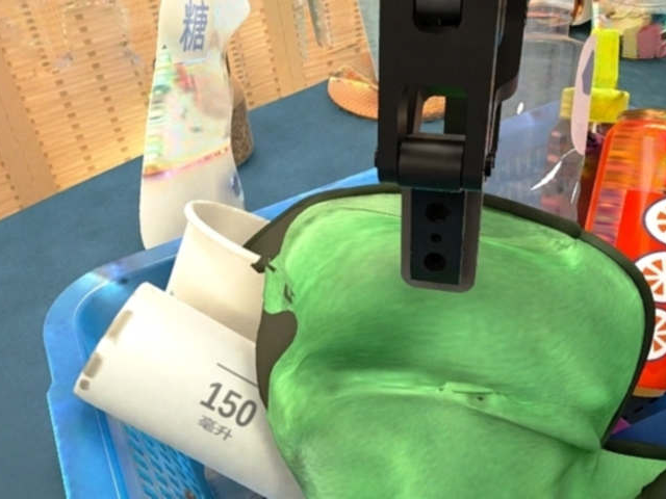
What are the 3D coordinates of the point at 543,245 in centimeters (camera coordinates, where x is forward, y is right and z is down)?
(23.7, 7.8, -0.1)

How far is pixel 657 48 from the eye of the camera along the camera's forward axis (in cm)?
67.3

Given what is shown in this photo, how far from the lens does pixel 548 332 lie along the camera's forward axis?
214mm

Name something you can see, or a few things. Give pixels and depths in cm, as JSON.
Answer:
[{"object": "round tub", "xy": [637, 35], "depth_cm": 66.6}]

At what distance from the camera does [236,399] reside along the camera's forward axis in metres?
0.231

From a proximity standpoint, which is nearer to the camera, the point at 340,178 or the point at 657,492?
the point at 657,492

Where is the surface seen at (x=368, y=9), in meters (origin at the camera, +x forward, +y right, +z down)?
(0.617, 0.034, -0.229)

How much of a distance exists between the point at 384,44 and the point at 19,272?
0.434m

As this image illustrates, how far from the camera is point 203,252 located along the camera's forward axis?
0.268 metres

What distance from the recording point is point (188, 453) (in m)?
0.239

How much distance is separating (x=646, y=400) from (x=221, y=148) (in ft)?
0.990

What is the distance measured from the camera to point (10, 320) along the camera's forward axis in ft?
1.473

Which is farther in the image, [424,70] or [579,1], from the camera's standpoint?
[579,1]

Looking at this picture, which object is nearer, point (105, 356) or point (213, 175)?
point (105, 356)

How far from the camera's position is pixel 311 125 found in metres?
0.628

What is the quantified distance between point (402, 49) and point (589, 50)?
22.4 cm

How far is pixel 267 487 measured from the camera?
9.37 inches

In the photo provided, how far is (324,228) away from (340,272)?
1.10 inches
